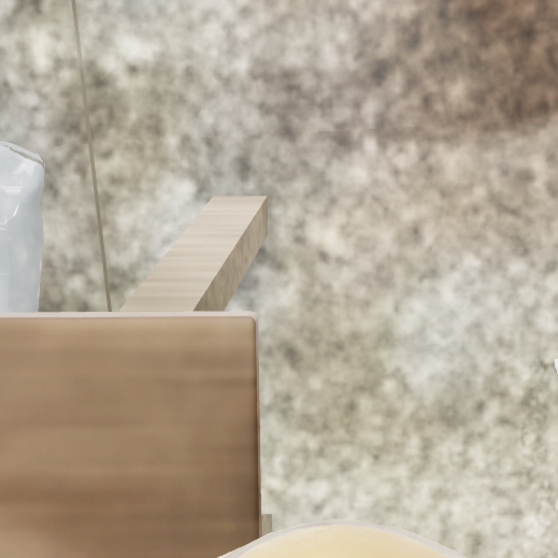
Does the spot at <156, 433> sit beyond the 30 inches mark from the camera? No.
For this image, determine the depth of the spot at <151, 391>. Roughly is fine. Write numbers in words. Fourteen inches.
is the camera less than 30 inches away from the spot at <47, 514> Yes.
Range to the spot at <148, 281>? Roughly is fine. Write numbers in words. Seventeen inches.
Find the distance between the spot at <202, 557> and the camera. Roughly is fine. Write numbers in words. Fourteen inches.
In this picture, how far from the camera is the spot at <31, 346>? Roughly is fine. Write numbers in words. Fourteen inches.
How far is the spot at <109, 358> from me, looking through this camera? Roughly is fine. Write numbers in words. Fourteen inches.
need distance the spot at <148, 281> to the spot at <156, 433>
Roughly is fine. Write numbers in words. Four inches.
